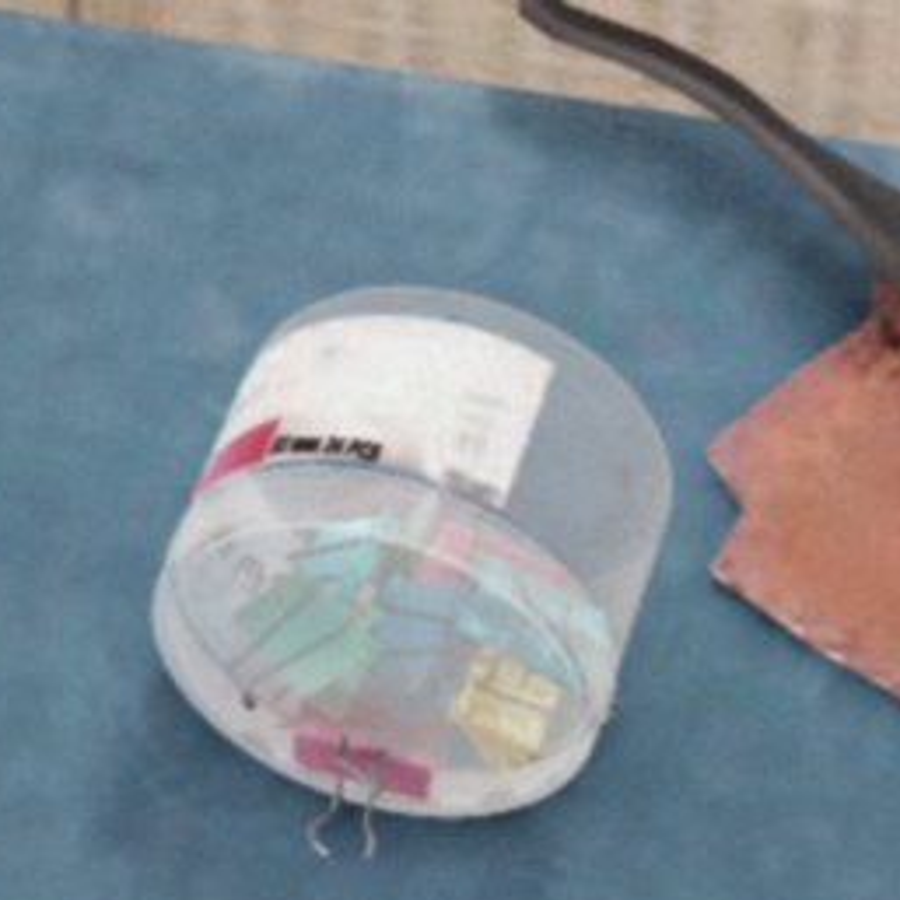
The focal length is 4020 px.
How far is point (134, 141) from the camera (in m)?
1.035
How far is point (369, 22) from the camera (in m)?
1.716
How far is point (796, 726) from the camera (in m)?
0.931
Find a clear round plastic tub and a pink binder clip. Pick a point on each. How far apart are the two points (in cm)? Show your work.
Clear round plastic tub: pixel (457, 407), depth ≈ 85.2 cm
Pink binder clip: pixel (379, 768), depth ≈ 90.0 cm
Offset across the image ≈ 8.1 cm
Depth offset = 90.0 - 85.2 = 4.8 cm
Straight-line distance = sqrt(offset across the image^2 + depth offset^2) = sqrt(8.1^2 + 4.8^2) = 9.4 cm
